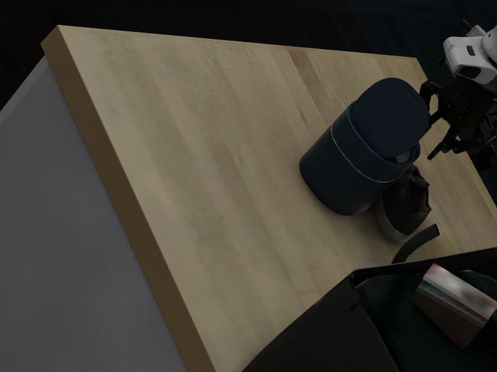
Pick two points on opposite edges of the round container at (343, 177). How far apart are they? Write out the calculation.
Real size: about 13.5 cm
Opposite edges: (308, 149), (374, 201)
Size in the image = sqrt((374 - 308)^2 + (201 - 149)^2) = 84 px
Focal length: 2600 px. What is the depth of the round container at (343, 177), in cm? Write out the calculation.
Depth = focal length * real size / size in the image = 2600 * 13.5 / 84 = 417.9 cm
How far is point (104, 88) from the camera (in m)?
4.022
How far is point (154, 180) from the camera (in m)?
3.948
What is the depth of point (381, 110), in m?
4.073
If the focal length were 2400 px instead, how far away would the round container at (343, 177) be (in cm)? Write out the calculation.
Depth = focal length * real size / size in the image = 2400 * 13.5 / 84 = 385.7 cm
